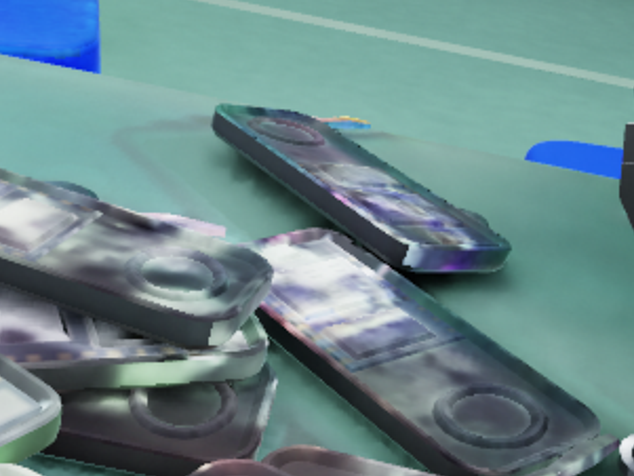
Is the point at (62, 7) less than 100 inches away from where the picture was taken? Yes
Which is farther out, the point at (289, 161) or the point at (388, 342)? point at (289, 161)
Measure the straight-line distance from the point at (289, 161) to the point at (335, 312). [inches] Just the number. 3
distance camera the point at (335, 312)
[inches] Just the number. 13
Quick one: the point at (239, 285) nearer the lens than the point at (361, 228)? Yes
